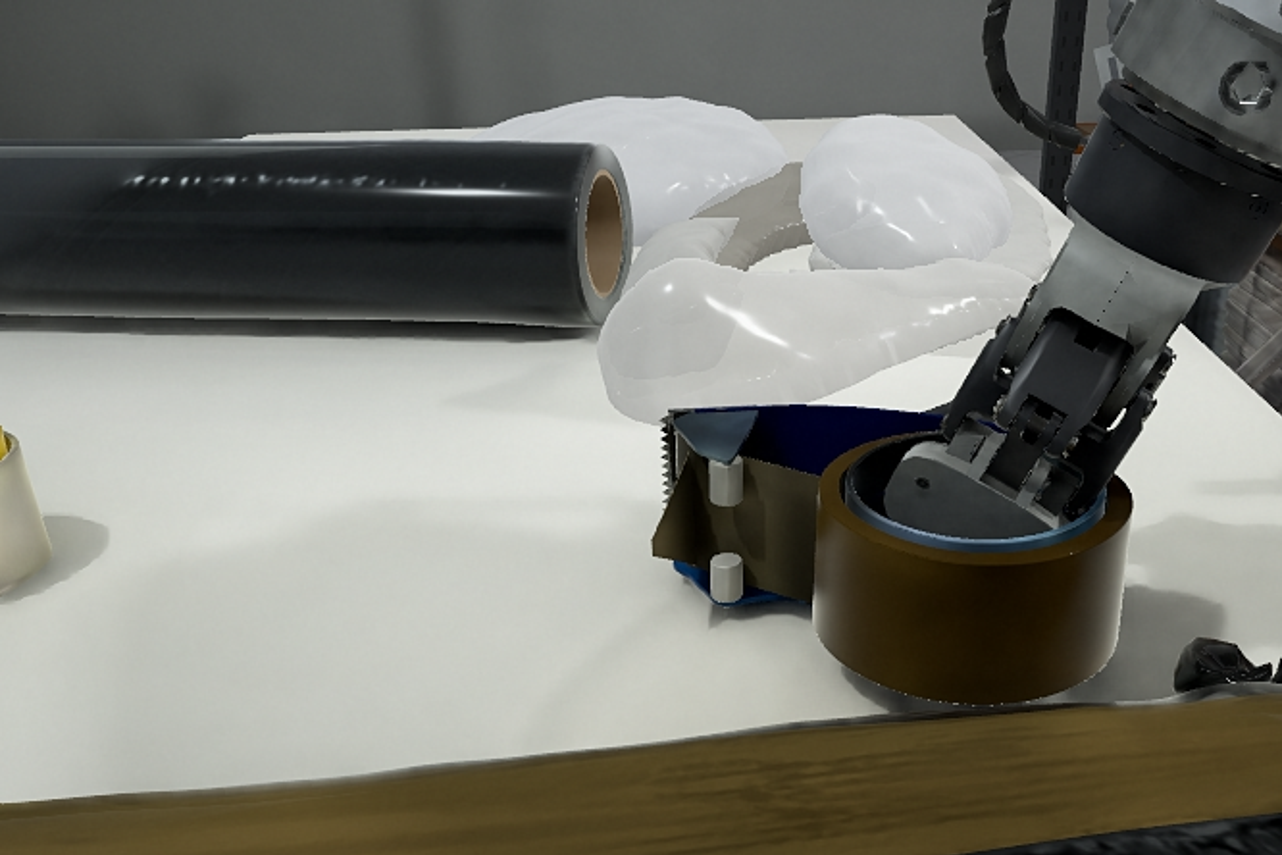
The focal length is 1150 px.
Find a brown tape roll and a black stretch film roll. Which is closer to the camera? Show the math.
Brown tape roll: pixel (928, 588), depth: about 31.3 cm
Black stretch film roll: pixel (410, 239), depth: about 63.7 cm
Comparison: 31.3 < 63.7
Closer to the camera: brown tape roll
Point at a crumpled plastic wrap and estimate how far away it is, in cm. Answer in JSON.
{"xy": [917, 262], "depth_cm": 68.7}
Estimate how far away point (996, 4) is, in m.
0.36
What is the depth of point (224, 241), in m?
0.65
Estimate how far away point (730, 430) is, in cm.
38.7
